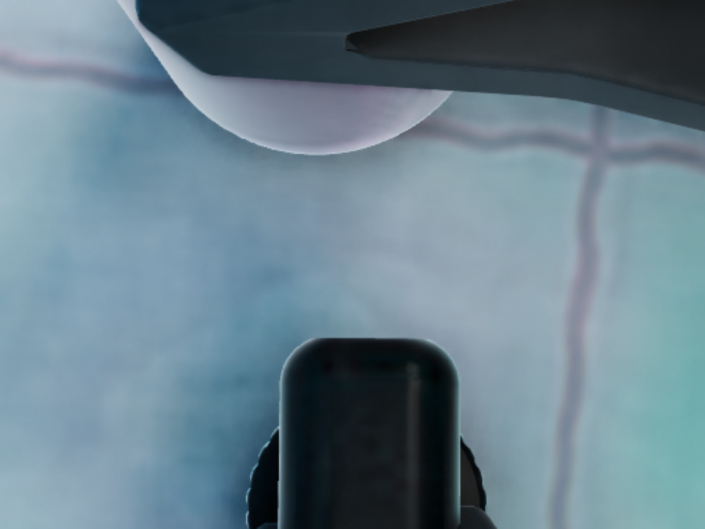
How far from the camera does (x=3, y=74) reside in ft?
0.528

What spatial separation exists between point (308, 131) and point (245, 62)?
3.6 centimetres

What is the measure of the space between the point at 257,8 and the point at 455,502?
0.048 metres

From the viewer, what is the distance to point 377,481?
9.9cm

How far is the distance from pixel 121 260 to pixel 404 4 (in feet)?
0.287

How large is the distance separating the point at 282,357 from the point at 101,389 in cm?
2.5

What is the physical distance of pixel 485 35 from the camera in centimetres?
9.2

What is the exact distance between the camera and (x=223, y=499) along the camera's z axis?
0.151 meters

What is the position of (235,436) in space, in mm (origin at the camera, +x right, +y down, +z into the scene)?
(-16, 23, 152)

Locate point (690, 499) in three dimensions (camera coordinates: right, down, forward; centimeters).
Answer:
(4.5, 3.1, 14.8)

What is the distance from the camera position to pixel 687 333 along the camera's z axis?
152 millimetres

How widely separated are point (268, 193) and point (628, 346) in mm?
53

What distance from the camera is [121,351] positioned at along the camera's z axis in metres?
0.154

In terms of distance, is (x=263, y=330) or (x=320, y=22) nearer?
(x=320, y=22)

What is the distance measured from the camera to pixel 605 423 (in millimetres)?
150

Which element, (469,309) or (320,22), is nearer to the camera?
(320,22)

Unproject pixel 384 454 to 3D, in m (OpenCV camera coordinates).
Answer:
(0.003, 0.017, 0.099)

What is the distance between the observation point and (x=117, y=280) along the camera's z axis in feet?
0.511

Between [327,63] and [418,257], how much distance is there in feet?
0.213

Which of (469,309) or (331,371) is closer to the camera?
(331,371)

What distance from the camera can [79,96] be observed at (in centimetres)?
16.0
